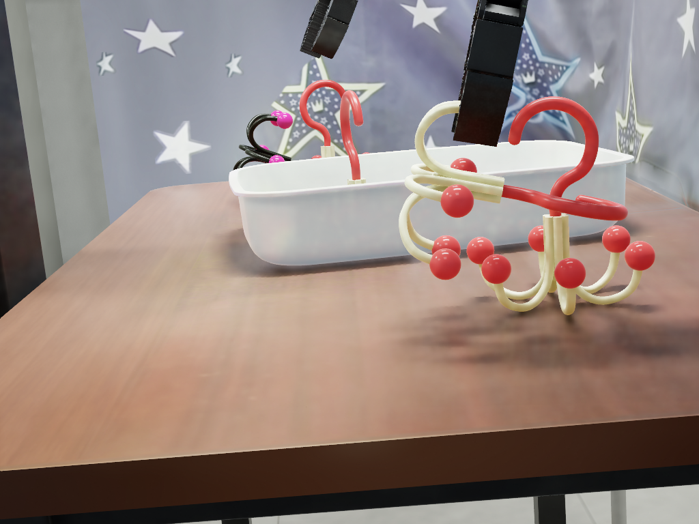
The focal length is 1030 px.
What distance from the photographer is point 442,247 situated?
684 mm

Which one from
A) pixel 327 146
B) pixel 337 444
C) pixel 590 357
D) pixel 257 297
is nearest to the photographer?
pixel 337 444

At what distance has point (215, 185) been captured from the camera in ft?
4.753

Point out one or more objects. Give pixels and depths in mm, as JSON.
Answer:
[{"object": "black hook", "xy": [278, 118], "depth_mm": 1213}]

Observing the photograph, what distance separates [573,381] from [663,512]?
60.56 inches

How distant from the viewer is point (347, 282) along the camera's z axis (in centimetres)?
81.5

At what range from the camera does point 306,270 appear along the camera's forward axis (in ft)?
2.855

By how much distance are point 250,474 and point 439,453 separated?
9.2cm

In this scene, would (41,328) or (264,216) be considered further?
(264,216)

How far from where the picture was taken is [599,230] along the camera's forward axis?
0.905 metres

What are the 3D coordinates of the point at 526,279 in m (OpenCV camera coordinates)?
(0.134, 0.013, 0.779)

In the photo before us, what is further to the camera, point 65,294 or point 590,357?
point 65,294

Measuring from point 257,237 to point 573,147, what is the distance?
1.198 ft

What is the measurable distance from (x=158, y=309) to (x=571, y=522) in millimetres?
1373

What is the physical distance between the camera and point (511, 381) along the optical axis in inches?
22.12

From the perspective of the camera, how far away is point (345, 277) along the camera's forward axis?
0.834m

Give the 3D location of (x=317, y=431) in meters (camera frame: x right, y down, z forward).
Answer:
(-0.016, 0.084, 0.513)

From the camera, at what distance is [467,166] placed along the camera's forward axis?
70.2 cm
